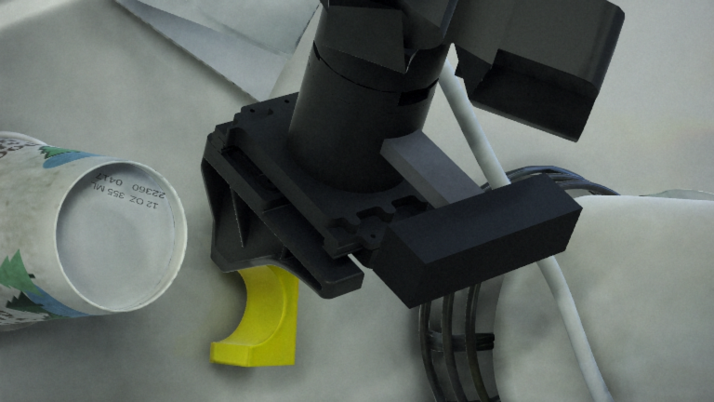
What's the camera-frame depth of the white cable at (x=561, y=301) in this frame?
859 mm
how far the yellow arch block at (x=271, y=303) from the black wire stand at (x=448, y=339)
113 mm
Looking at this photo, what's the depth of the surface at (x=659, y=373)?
843 mm
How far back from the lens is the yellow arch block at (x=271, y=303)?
884 mm
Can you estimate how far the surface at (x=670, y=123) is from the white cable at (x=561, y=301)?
255 mm
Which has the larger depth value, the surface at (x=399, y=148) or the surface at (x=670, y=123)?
the surface at (x=670, y=123)
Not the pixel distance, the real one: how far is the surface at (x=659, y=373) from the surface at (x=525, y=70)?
193 mm
